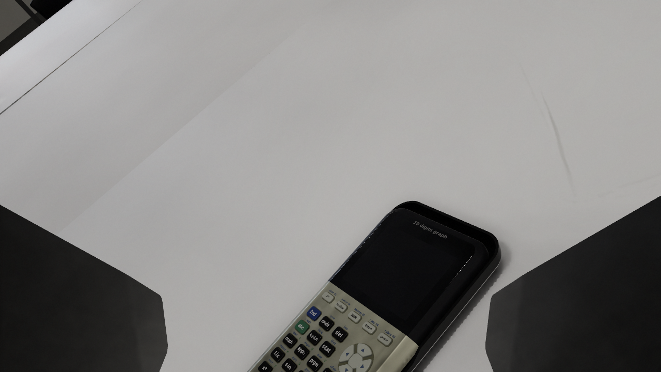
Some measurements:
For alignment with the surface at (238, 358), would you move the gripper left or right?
Left
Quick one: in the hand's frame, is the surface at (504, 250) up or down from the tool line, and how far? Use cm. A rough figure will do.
Down: 10 cm
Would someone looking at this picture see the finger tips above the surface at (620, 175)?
No
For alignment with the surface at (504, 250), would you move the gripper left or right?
Right
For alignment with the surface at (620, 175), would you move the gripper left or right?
Right
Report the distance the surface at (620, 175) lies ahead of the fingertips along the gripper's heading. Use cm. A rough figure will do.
22 cm
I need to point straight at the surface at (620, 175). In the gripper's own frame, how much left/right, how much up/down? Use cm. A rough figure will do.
Right: 16 cm, down: 5 cm
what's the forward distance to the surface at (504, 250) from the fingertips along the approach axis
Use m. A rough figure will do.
0.21 m
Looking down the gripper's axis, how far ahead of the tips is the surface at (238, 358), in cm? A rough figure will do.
23 cm
